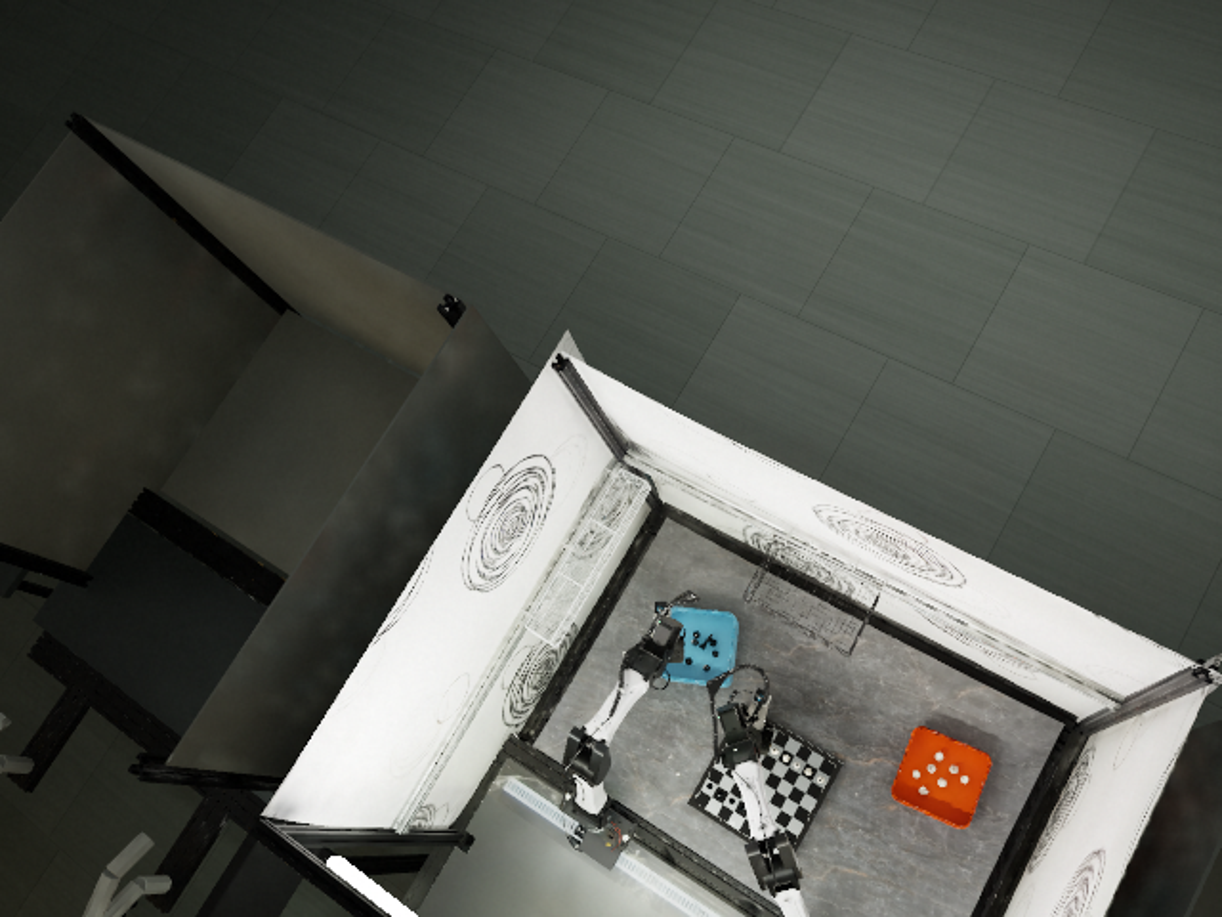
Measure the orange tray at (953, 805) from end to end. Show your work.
Actual size: about 18.6 cm
Opposite edges: (925, 813), (956, 741)
Size in pixels = sqrt((956 - 925)^2 + (813 - 741)^2) = 78 px
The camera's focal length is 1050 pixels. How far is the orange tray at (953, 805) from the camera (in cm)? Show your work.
Distance from the camera = focal length * actual size / size in pixels = 1050 * 18.6 / 78 = 250.4 cm
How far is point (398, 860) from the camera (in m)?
3.18
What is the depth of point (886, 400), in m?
3.64
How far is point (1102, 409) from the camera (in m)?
3.45
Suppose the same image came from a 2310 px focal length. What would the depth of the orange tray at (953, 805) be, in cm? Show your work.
Distance from the camera = focal length * actual size / size in pixels = 2310 * 18.6 / 78 = 550.8 cm
